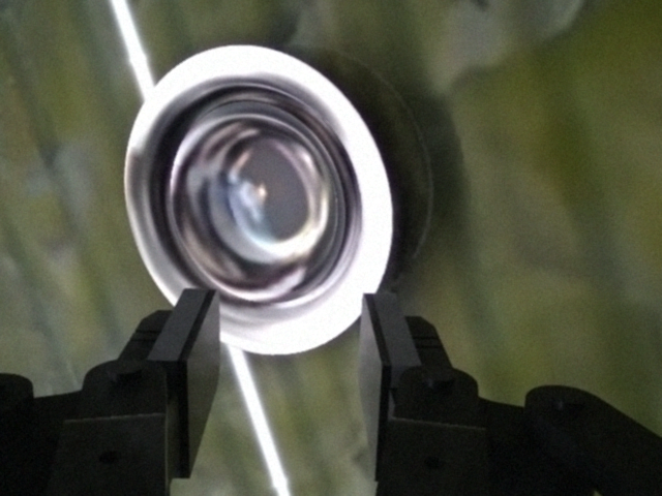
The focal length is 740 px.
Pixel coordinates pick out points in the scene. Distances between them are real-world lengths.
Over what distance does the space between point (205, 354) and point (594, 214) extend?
0.423 ft

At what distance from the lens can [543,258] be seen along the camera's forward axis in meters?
0.225

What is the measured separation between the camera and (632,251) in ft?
0.700

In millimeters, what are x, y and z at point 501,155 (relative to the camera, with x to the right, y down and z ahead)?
(51, -28, 222)

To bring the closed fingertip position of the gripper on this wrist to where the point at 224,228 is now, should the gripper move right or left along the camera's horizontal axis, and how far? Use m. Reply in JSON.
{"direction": "left", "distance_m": 0.030}

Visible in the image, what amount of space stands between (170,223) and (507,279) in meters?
0.120

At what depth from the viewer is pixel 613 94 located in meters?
0.204

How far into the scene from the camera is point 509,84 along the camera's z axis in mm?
216

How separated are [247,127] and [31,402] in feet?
0.517

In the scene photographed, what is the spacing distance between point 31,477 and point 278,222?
163 mm

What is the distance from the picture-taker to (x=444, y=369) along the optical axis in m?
0.115

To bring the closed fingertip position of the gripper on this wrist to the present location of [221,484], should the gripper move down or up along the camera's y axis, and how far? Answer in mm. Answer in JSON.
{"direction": "down", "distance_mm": 79}

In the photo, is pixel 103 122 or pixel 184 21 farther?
pixel 103 122

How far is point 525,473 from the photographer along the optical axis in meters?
0.108

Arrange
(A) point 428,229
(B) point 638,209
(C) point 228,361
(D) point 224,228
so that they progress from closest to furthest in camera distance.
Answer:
(B) point 638,209, (A) point 428,229, (D) point 224,228, (C) point 228,361

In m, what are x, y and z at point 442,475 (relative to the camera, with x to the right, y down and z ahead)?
(0.012, 0.025, 0.082)

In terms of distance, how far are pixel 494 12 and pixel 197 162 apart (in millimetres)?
111

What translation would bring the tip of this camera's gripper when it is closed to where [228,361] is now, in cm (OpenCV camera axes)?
(-3.2, 2.4, 13.8)

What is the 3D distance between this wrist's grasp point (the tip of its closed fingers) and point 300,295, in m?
0.095

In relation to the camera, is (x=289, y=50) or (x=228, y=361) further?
(x=228, y=361)

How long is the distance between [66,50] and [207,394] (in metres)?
0.191

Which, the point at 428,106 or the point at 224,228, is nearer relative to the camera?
the point at 428,106

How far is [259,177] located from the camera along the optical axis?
10.23 inches

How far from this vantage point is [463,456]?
8.6 centimetres

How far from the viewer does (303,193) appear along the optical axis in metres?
0.254

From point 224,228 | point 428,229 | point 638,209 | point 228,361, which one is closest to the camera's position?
point 638,209

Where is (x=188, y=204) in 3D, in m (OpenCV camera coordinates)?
(-0.050, -0.016, 0.262)
